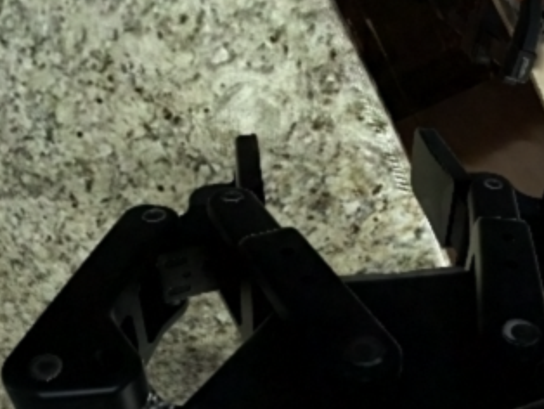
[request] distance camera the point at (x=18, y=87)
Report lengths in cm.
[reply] 37.2
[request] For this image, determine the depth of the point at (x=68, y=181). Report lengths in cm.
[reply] 41.0
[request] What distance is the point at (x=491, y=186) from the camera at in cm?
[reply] 12.5
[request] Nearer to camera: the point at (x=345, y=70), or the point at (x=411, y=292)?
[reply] point at (x=411, y=292)
